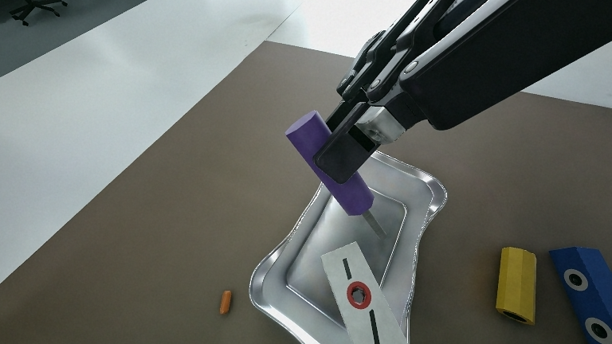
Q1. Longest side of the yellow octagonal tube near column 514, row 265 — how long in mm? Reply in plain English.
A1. It's 73 millimetres long.

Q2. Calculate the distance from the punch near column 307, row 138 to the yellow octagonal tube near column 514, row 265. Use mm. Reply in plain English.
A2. Looks like 285 millimetres.

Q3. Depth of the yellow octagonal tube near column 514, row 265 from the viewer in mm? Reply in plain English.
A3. The yellow octagonal tube near column 514, row 265 sits about 217 millimetres away.

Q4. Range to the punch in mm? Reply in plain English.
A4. Looks like 97 millimetres.

